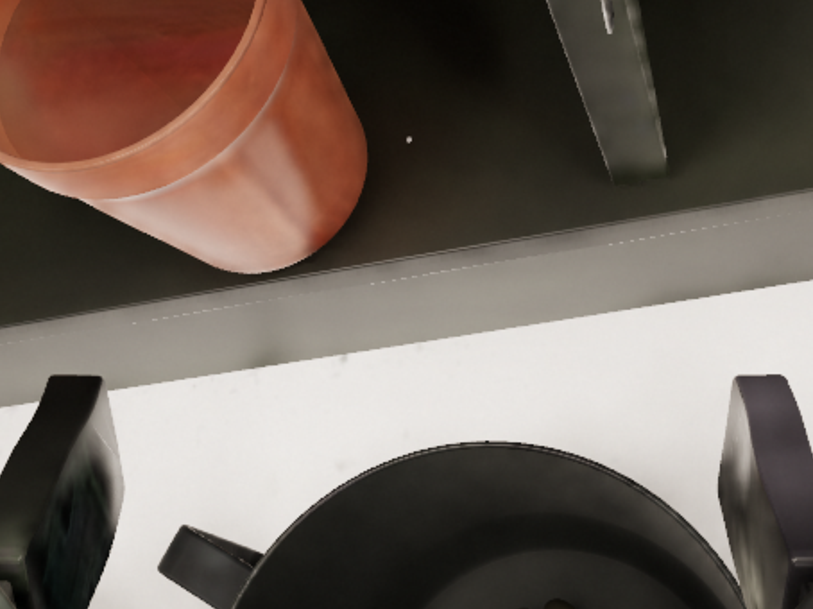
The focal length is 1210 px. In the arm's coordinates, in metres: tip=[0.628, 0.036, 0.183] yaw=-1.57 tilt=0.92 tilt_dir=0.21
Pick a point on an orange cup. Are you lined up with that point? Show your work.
Orange cup: pixel (185, 72)
Where the gripper would land if lowered vertically: (604, 544)
Error right in the picture ≈ -0.090 m
Error up in the picture ≈ 0.112 m
Picture right, in the arm's axes = (cos(yaw), sin(yaw)) = (cos(-1.57), sin(-1.57)) = (0.001, -1.000)
Picture up, in the arm's axes = (-sin(yaw), cos(yaw)) = (1.000, 0.001)
Move = error right · picture right + error up · picture up = -0.090 · (0.001, -1.000) + 0.112 · (1.000, 0.001) = (0.112, 0.090) m
Goal = tip + move = (0.628, 0.036) + (0.112, 0.090) = (0.740, 0.126) m
Length of the move = √(0.112² + 0.090²) = 0.144 m
Lined up (within 0.02 m)? 0.144 ≥ 0.02, so no
